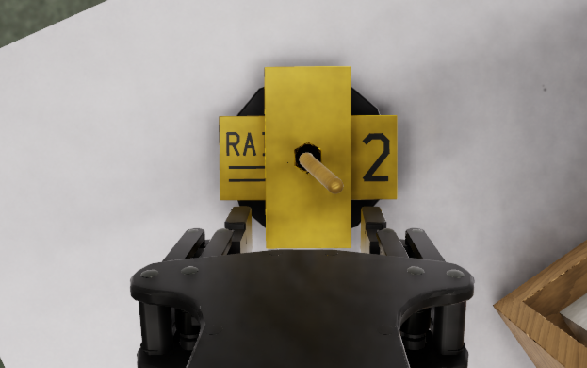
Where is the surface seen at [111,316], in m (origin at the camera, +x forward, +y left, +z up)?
(0.240, 0.084, -0.061)

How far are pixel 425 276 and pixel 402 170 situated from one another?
0.105 meters

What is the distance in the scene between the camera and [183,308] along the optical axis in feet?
0.405

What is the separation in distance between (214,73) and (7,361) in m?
0.164

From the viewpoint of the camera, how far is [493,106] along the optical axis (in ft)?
0.745

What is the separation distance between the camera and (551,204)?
0.229 m

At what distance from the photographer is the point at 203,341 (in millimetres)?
105

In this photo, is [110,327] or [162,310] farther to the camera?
[110,327]

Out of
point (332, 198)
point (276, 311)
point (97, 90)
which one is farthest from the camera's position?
point (97, 90)

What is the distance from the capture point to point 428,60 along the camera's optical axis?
22.7 cm

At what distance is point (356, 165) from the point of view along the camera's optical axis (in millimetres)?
216

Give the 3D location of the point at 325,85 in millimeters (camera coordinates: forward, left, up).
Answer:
(210, -13, 41)

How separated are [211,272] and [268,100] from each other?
0.314ft

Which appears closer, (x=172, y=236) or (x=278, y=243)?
(x=278, y=243)

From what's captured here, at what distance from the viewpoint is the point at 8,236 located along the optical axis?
24.0 centimetres

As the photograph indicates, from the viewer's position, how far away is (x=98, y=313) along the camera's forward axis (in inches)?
9.46

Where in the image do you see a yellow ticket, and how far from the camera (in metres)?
(313, 112), 0.211 metres

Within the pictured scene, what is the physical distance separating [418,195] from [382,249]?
7.3 centimetres
